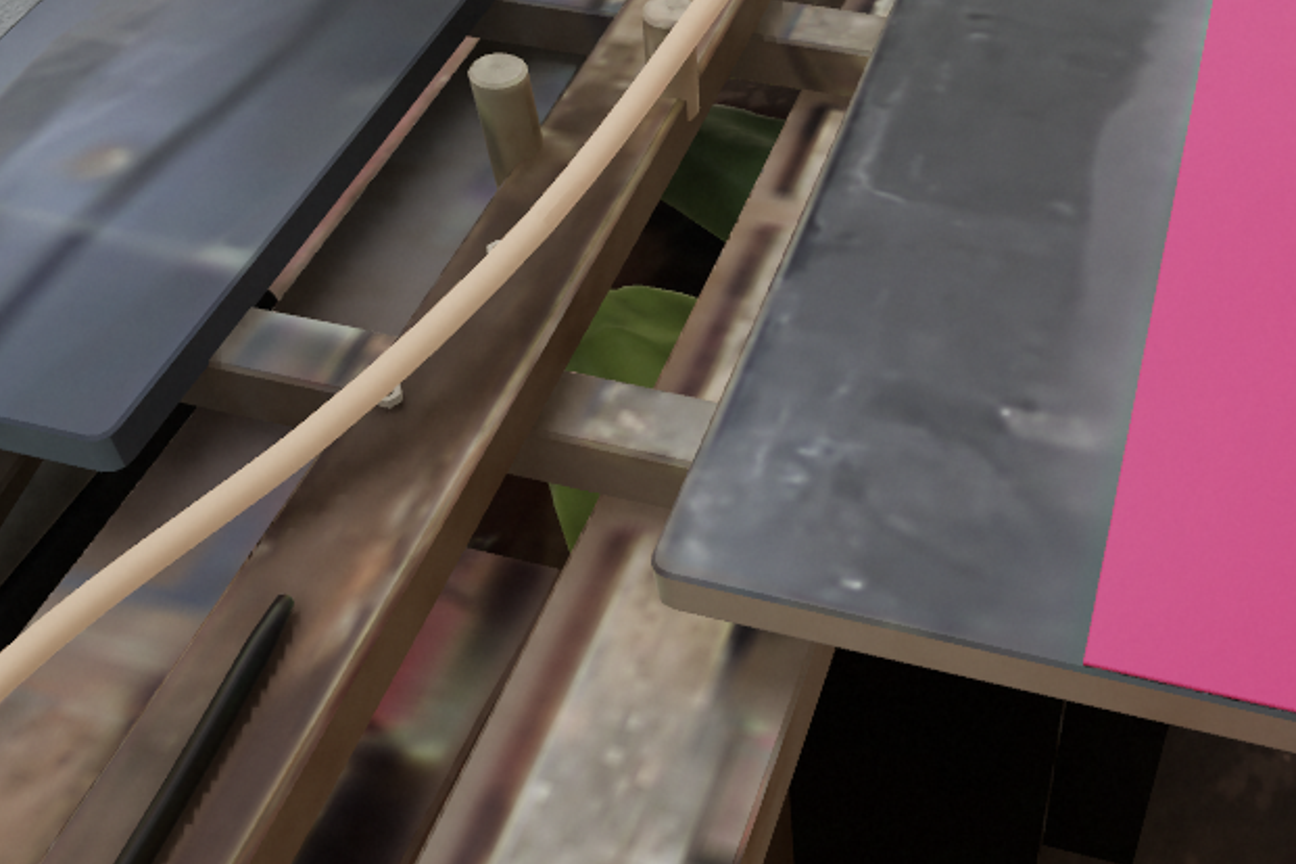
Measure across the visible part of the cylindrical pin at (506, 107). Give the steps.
True span: about 4.4 cm
Edge pixels: (493, 54), (520, 160)
Span in the image = sqrt((520 - 493)^2 + (160 - 54)^2) = 109 px
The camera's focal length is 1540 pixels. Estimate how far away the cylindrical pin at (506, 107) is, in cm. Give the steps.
Depth = focal length * true span / span in the image = 1540 * 4.4 / 109 = 62.2 cm
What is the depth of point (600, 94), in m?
0.661
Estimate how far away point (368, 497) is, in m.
0.502
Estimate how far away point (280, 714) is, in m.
0.444
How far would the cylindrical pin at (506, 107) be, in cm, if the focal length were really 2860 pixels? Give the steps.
Depth = focal length * true span / span in the image = 2860 * 4.4 / 109 = 115.4 cm
